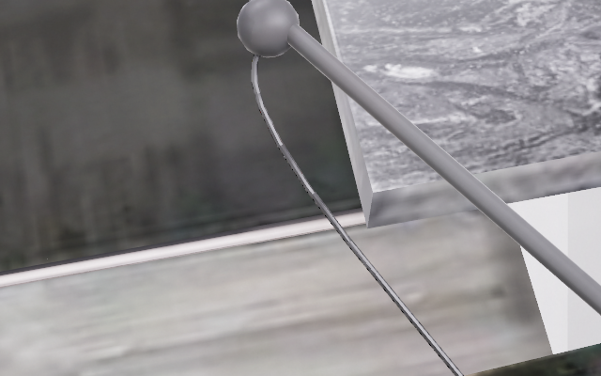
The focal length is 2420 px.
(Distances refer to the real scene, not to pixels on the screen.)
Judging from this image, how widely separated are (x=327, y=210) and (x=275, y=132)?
58mm

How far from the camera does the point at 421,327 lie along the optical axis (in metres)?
1.493

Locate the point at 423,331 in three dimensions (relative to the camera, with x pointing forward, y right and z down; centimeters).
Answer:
(149.2, 7.6, 8.8)

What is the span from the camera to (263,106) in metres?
1.501

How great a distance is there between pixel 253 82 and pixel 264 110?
19 millimetres

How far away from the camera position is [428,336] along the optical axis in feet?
4.896

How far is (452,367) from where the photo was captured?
4.892 ft

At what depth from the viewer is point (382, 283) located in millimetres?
1494

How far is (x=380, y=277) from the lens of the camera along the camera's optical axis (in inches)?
58.85

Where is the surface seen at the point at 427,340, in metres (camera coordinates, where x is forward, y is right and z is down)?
(1.493, 0.079, 0.094)

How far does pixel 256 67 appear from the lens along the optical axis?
1.501 m

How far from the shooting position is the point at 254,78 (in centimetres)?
150.1

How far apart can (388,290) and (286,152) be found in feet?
0.349

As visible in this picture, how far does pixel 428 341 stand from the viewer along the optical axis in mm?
1493

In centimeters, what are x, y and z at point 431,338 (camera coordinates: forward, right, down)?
(149.2, 8.1, 9.3)
